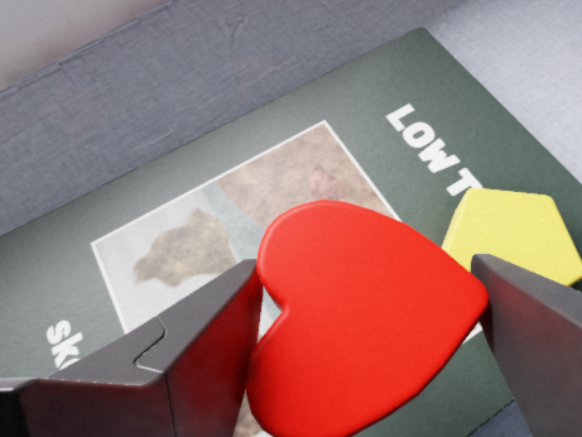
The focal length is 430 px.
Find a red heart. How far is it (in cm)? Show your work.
Location: (408, 305)
Endpoints: (260, 425), (409, 226)
Span in the image = √((409 − 260)² + (425 − 226)²) = 249 px
Physical span ≈ 5.2 cm
Distance = focal length × physical span / span in the image = 430 × 5.2 / 249 = 9.0 cm
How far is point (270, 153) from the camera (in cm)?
19.9
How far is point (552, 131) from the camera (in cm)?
23.9
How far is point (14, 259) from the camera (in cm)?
17.8
